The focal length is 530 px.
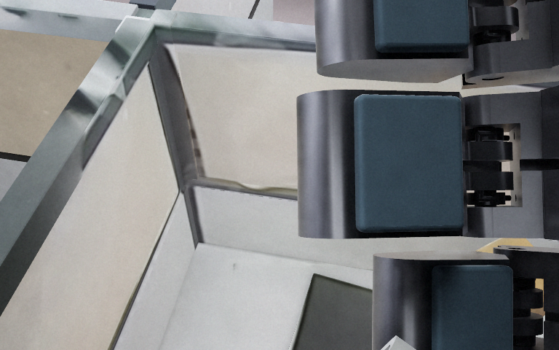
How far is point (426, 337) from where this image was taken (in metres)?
0.10

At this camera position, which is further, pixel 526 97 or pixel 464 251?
pixel 464 251

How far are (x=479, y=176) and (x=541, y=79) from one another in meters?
0.03

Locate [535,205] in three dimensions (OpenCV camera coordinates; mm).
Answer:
(46, 6, 95)

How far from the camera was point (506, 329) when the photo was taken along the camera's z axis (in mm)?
99

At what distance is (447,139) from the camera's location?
0.283 feet

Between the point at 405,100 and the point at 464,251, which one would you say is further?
the point at 464,251

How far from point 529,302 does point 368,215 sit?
5.2 centimetres

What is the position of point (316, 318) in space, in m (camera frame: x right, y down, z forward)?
(0.046, 0.174, 0.645)

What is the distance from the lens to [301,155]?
90 mm

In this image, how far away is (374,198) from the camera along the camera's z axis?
84 millimetres

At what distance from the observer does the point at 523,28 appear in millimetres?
99

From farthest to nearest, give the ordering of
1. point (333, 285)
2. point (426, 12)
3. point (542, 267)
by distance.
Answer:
point (333, 285) > point (542, 267) > point (426, 12)

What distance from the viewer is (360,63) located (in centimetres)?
8.8

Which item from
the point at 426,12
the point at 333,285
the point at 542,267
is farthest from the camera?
the point at 333,285

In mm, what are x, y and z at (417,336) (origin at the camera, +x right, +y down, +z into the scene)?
(26, 30, 98)

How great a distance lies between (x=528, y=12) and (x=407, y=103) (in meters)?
0.03

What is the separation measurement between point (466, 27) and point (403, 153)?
23 mm

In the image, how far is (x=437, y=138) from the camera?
8.6 cm

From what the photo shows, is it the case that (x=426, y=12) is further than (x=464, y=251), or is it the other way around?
(x=464, y=251)

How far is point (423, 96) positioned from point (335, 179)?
0.064 feet

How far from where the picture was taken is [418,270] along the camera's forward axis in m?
0.10
